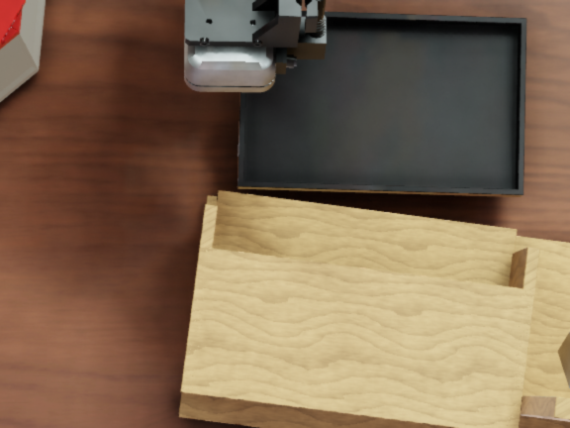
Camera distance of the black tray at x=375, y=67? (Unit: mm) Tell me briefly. Roughly 1185 mm.
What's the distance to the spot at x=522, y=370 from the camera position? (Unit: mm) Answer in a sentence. I'd say 1100 mm.
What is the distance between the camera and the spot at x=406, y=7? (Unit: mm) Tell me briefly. About 1216 mm.
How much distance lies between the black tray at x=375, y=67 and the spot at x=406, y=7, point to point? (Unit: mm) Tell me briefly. Close to 49 mm.
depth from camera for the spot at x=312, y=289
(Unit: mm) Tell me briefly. Roughly 1099 mm from the viewpoint.
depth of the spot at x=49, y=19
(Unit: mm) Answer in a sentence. I'd say 1209 mm.
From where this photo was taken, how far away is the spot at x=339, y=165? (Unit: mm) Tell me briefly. 1181 mm from the camera.
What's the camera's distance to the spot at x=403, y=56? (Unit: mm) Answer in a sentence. It's about 1186 mm away.
